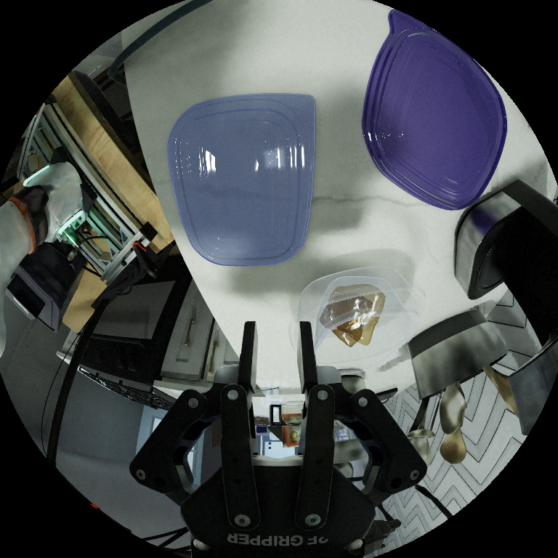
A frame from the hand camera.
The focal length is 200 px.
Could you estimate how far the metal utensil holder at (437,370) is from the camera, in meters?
It's roughly 0.262 m from the lens.

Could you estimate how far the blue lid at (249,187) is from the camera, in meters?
It's roughly 0.154 m from the lens.

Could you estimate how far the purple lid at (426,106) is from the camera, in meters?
It's roughly 0.089 m from the lens.

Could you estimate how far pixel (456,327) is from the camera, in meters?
It's roughly 0.281 m from the lens.

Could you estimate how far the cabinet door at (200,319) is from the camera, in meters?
It's roughly 0.943 m from the lens.

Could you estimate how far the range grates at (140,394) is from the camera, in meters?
It's roughly 0.766 m from the lens.

